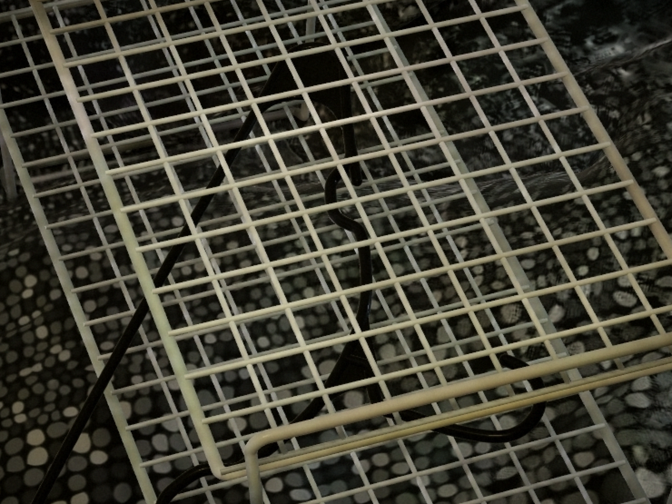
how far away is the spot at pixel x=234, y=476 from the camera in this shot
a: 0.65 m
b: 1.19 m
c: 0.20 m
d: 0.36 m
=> b
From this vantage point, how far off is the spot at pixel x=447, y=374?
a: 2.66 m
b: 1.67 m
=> b
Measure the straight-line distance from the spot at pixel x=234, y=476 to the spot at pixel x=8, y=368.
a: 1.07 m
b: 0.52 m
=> b
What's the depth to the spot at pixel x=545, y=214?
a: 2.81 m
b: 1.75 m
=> b
